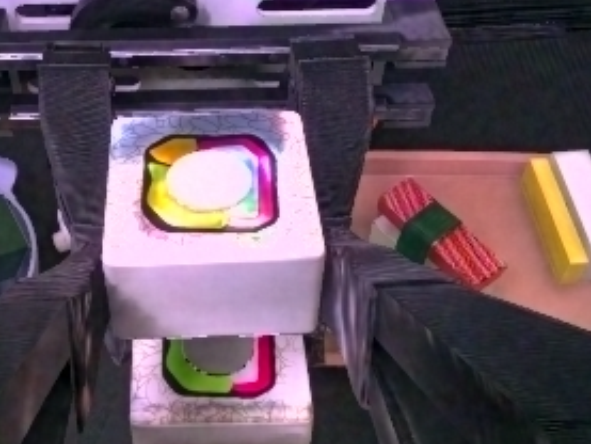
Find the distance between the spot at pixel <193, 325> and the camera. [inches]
5.9 inches
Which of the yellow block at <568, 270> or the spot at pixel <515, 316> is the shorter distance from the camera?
the spot at pixel <515, 316>
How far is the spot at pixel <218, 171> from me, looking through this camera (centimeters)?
15.1 centimeters
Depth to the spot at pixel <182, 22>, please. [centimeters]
24.8 centimeters
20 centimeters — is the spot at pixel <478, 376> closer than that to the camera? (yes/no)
yes
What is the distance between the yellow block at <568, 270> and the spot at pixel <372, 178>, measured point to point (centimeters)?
12.9 centimeters
